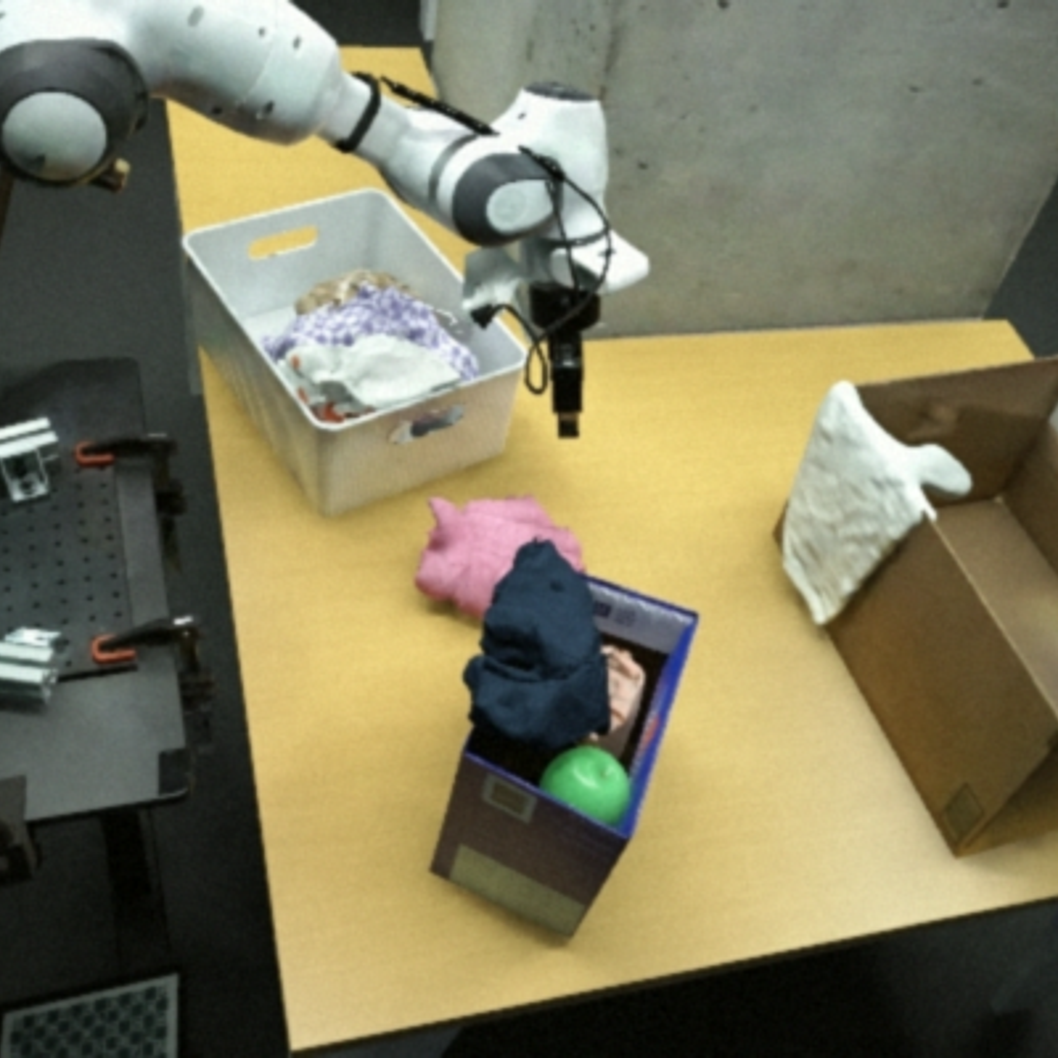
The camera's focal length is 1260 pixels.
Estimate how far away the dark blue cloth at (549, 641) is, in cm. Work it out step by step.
Physical size: about 10.8 cm
Opposite edges: (479, 646), (600, 639)
Size in pixels = sqrt((600 - 479)^2 + (646 - 639)^2) = 121 px
Distance = focal length * physical size / size in pixels = 1260 * 10.8 / 121 = 112.5 cm
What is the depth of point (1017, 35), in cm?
160.8
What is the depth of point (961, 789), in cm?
132.1
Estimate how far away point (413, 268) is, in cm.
168.2
